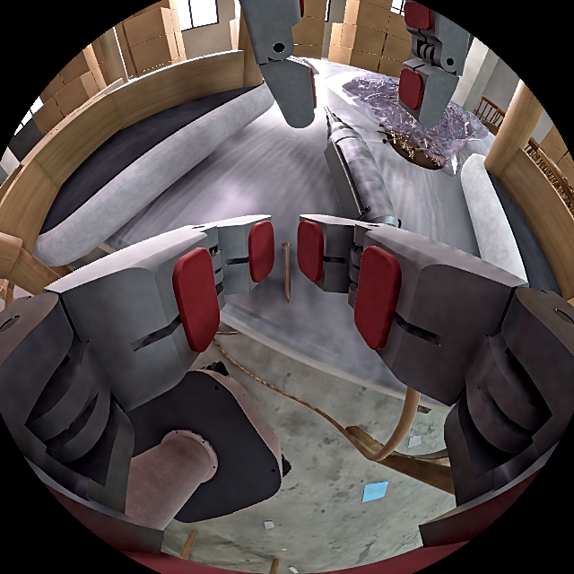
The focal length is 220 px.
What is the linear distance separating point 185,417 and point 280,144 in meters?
0.701

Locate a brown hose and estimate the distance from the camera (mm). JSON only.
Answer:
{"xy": [409, 410], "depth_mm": 108}

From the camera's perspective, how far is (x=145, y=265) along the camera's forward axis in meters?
0.041

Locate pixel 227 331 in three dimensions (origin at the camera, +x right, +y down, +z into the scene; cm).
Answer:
(-25.1, 18.7, 87.2)

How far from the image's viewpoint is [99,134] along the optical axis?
0.476ft

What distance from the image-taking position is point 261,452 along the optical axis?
49.0 cm

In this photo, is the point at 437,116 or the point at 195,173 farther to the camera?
the point at 195,173

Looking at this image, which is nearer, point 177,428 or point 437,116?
point 437,116

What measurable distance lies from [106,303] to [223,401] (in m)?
0.622

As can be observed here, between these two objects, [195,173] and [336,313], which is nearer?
[336,313]

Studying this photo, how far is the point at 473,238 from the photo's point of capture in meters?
0.179

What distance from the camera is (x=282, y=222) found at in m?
0.172

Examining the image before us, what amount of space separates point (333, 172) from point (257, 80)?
21.0 cm

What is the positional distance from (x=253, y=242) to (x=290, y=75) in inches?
3.94

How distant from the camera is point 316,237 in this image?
0.332ft

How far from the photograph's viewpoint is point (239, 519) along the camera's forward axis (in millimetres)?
538

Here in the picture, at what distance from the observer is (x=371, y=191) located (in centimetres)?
14.4

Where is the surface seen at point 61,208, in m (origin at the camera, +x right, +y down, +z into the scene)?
(-0.232, -0.081, 0.123)
